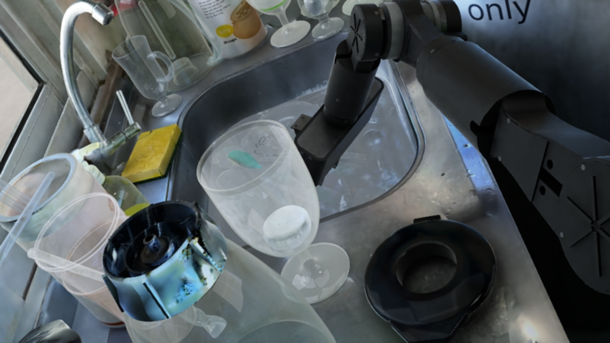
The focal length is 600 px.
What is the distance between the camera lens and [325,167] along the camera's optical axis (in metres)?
0.725

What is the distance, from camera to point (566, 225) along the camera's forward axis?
1.155ft

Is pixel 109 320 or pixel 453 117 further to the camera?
pixel 109 320

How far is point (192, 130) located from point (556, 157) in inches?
29.54

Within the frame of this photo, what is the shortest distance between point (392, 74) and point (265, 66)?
0.859 ft

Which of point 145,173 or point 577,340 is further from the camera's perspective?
point 577,340

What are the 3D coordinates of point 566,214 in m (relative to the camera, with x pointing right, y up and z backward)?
(0.152, -0.025, -0.352)

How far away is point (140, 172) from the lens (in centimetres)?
90.4

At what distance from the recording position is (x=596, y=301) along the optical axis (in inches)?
52.80

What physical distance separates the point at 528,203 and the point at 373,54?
731 millimetres

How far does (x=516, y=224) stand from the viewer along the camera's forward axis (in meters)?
1.269

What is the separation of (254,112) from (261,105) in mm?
19

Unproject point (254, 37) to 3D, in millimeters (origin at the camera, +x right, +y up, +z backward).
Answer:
(-90, 240, -1085)

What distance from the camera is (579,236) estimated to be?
1.113ft

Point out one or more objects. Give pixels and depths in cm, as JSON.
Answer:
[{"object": "stemmed glass", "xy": [317, 11], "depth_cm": 99.0}, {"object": "translucent strip", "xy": [53, 261], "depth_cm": 52.1}, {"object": "black blender lid", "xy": [433, 327], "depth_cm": 51.9}, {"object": "empty glass mug", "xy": [138, 46], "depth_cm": 102.4}, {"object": "clear glass", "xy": [268, 213], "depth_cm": 53.1}]

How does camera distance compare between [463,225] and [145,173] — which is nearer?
[463,225]

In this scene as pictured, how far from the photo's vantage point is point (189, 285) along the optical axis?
42.6 centimetres

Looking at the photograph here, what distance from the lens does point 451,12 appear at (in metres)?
0.594
